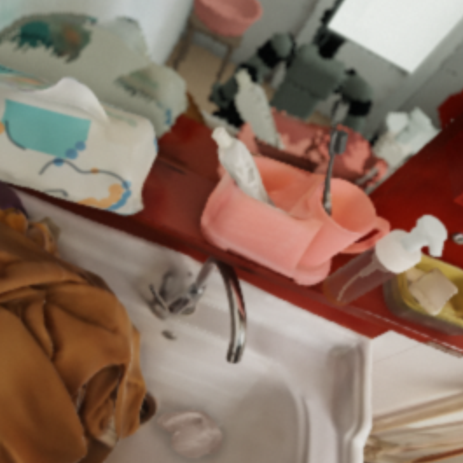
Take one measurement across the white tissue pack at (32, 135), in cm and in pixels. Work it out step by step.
True size ≈ 12.7 cm
Edges: (19, 184), (48, 81)
Size in the image = √((48 - 19)² + (184 - 81)²) = 107 px
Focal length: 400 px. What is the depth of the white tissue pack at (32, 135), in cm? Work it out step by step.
Distance from the camera = focal length × true size / size in the image = 400 × 12.7 / 107 = 47.5 cm
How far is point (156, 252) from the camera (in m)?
0.74
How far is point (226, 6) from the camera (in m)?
0.39
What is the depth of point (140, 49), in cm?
45.3
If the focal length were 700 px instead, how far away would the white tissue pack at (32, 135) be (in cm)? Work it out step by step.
Distance from the camera = focal length × true size / size in the image = 700 × 12.7 / 107 = 83.1 cm
